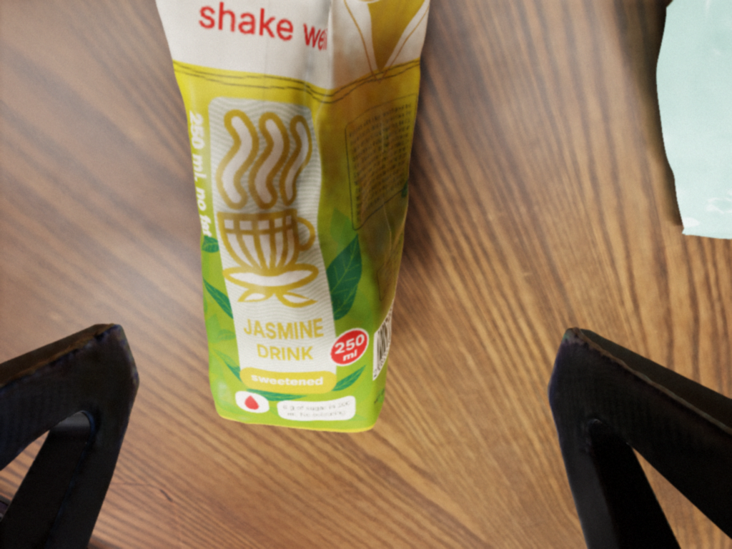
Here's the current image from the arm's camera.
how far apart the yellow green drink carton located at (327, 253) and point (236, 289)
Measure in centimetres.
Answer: 2.3 cm
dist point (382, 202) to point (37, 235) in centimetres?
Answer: 11.8 cm
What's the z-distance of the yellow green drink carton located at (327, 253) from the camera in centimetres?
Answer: 11.0 cm
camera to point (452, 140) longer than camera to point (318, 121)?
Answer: yes
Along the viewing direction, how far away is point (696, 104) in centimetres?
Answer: 11.5 cm
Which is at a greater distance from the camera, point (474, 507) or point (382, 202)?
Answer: point (474, 507)
